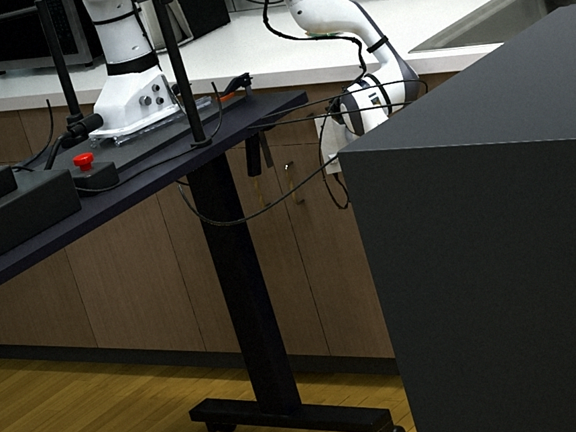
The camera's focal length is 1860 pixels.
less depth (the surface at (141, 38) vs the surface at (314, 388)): surface at (141, 38)
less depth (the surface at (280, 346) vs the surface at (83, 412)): surface at (280, 346)
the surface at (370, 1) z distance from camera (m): 4.88
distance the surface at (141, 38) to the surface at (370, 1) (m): 0.97
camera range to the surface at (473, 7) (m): 4.46
